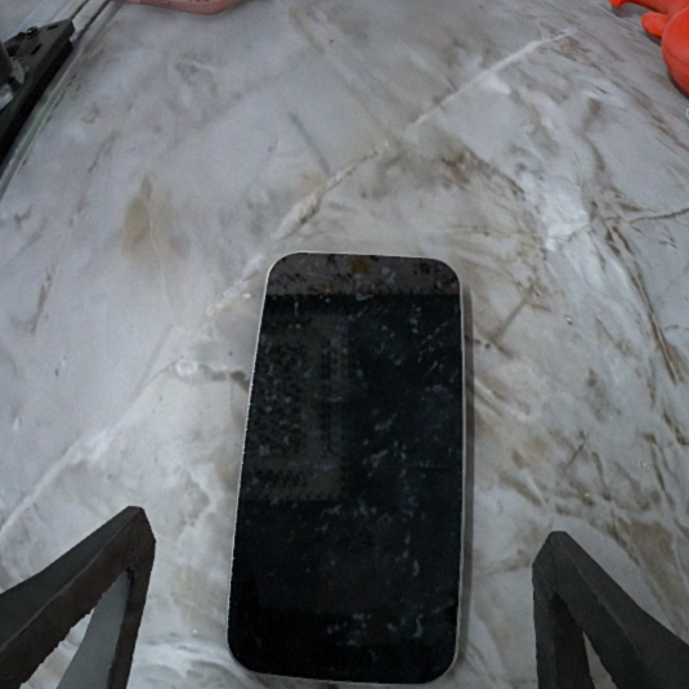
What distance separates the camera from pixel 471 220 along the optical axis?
0.647 ft

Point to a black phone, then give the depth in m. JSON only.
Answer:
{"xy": [311, 511], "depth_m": 0.141}

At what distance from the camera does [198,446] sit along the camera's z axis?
158 mm

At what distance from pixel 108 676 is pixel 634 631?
10.1 cm

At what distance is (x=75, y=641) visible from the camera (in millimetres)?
128

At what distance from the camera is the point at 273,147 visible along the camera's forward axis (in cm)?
21.8

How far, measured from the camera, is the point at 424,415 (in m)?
0.152

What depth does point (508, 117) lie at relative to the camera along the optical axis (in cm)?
22.8

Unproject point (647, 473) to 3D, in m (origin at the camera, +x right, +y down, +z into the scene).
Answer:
(0.112, 0.047, 0.150)

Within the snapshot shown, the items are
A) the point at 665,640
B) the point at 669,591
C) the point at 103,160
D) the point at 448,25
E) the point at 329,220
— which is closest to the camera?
the point at 665,640

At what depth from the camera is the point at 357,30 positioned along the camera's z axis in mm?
267

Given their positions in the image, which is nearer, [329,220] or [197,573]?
[197,573]

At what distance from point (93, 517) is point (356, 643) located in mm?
100

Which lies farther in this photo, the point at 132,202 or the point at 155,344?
the point at 132,202

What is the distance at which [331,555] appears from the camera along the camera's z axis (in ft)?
0.443

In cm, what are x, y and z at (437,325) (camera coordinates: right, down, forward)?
(3.2, -0.7, 16.4)

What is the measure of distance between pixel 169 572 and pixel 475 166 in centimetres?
21.1

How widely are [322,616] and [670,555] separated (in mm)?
127
